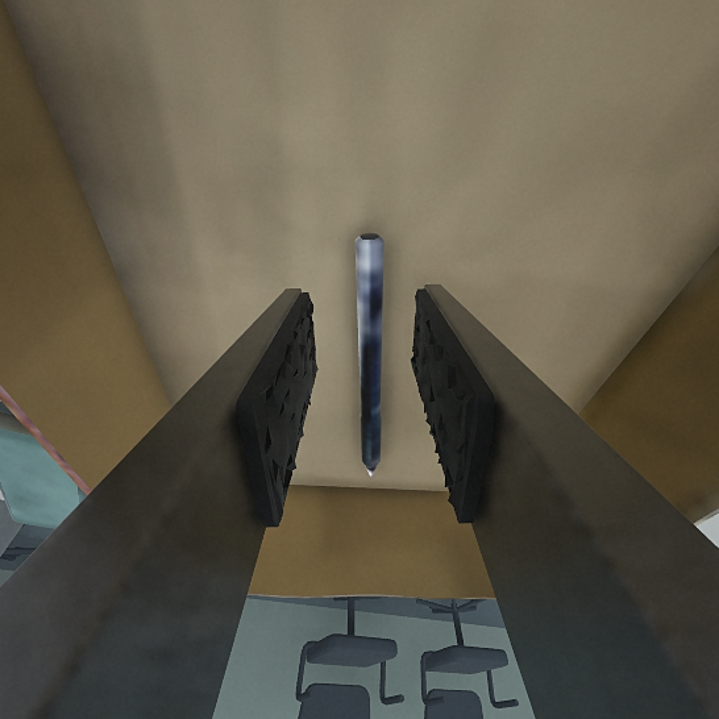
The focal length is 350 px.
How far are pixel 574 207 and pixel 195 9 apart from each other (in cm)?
12.2

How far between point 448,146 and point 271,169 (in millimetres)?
55

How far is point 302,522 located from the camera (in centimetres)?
21.6

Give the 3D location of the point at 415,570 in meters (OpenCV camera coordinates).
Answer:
(0.033, 0.124, 0.197)

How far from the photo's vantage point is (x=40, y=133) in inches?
3.88

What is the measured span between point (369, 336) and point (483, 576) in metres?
0.160

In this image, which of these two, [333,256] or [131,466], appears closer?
[131,466]

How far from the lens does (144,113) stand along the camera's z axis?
103mm

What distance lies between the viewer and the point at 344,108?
0.337 feet

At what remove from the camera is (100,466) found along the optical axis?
11.9 cm

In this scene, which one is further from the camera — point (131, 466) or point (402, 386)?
point (402, 386)

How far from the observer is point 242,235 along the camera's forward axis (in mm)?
125

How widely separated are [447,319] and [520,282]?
90mm

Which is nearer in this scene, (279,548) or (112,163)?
(112,163)

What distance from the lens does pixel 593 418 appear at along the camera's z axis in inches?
7.00

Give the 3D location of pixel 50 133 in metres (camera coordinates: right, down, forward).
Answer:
(-0.087, -0.064, 0.103)

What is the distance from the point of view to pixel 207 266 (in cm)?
13.3
